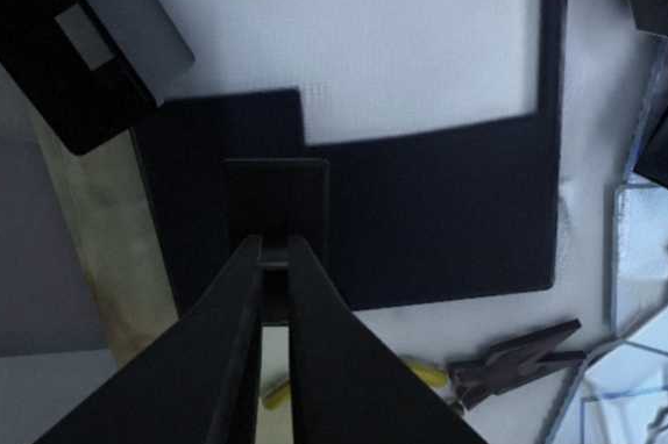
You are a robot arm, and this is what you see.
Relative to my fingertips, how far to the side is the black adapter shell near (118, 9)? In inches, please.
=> 1.4 to the left
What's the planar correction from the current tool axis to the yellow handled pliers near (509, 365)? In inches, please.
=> 3.3 to the right, then 3.6 down
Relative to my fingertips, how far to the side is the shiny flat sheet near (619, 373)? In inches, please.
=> 5.0 to the right
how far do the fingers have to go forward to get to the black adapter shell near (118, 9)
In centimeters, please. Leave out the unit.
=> 3.1
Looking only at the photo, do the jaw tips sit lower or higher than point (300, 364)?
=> Higher
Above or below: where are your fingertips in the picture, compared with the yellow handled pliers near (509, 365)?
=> Above
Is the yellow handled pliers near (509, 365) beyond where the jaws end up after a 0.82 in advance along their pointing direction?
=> Yes
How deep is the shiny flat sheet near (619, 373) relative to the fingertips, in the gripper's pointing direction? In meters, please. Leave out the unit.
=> 0.043
